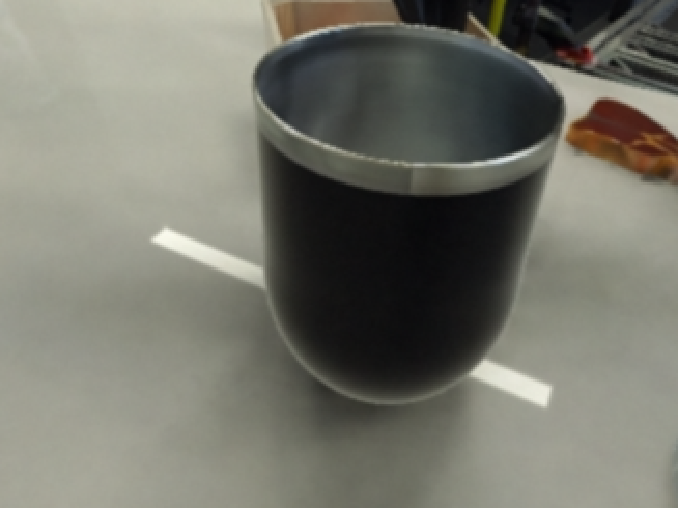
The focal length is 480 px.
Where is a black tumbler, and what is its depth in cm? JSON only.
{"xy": [401, 171], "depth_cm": 9.7}
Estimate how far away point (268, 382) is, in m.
0.190
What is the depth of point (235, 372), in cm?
19.2
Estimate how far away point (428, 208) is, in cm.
10.4
